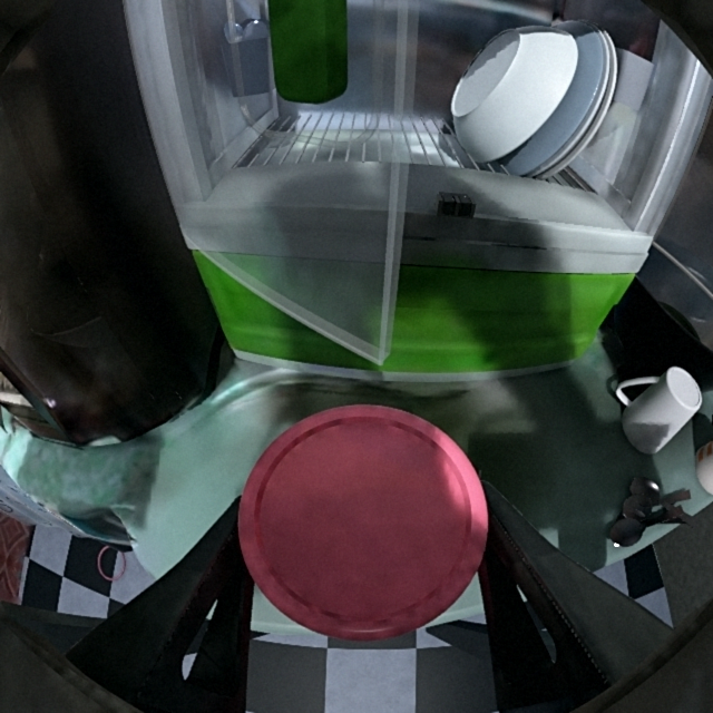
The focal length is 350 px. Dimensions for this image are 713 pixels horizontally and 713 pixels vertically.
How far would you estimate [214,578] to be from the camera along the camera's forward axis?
6.2 cm

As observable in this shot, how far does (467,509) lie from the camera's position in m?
0.074

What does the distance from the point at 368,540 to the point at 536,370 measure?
16.97 inches

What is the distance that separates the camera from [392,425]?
8.9 cm

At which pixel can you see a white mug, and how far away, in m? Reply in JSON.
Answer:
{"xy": [673, 403], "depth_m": 0.285}

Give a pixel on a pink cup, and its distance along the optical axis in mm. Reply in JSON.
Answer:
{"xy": [347, 490], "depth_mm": 79}

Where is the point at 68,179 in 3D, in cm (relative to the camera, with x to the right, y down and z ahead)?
(-20.8, -12.8, 16.7)

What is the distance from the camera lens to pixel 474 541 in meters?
0.068

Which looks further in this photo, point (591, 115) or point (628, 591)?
point (628, 591)

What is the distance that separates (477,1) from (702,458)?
73.1cm

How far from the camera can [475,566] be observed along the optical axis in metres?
0.065

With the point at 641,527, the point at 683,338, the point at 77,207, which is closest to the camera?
the point at 77,207

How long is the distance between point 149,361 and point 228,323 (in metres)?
0.106

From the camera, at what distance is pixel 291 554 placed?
6.9 cm

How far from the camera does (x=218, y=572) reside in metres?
0.065

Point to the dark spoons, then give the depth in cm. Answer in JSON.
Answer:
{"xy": [641, 505], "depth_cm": 29.3}

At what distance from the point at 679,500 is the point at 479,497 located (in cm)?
46.4

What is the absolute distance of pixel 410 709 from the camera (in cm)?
65.8

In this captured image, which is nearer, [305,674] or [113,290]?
[113,290]

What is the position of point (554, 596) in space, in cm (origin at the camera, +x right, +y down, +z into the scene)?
(3.7, 4.5, 4.7)
